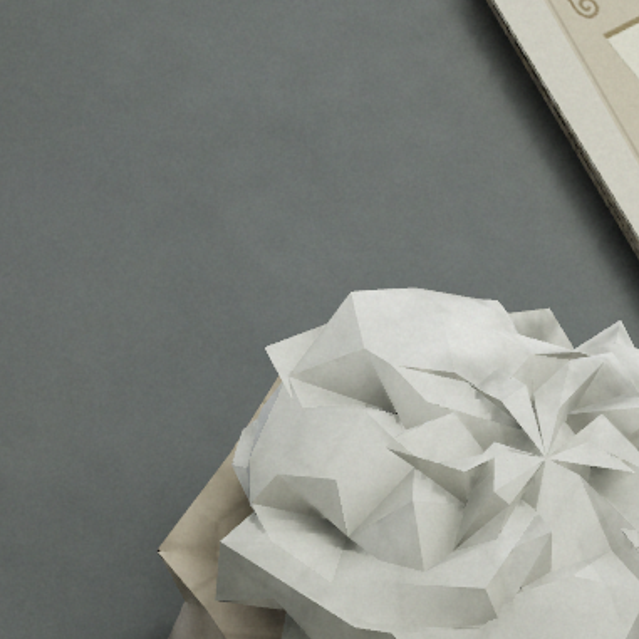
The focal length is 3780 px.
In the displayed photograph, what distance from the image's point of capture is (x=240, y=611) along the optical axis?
0.535 m

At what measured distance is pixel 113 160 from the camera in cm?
63.6

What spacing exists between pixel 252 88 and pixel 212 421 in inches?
2.69

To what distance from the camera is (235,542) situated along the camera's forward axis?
512 mm

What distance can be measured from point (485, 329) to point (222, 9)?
149 millimetres

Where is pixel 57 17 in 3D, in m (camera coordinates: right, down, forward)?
(-0.045, -0.052, 0.648)

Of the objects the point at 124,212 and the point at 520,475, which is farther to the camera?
the point at 124,212

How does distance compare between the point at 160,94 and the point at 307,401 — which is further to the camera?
the point at 160,94

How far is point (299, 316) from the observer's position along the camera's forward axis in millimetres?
632

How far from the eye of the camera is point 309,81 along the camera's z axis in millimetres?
658

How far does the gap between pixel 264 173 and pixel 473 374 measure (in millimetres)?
132

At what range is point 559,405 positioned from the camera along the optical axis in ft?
1.698

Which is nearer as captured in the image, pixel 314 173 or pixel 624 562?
pixel 624 562

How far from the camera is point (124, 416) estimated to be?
2.004ft

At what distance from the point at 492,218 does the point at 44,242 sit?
82mm

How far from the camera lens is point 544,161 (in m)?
0.666

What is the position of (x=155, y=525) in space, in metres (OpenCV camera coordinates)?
(-0.026, 0.033, 0.602)

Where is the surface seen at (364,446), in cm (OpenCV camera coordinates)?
(0.6, 1.7, 51.1)

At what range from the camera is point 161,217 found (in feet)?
2.078

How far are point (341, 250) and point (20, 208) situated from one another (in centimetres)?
5.6

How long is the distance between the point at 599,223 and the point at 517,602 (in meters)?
0.170
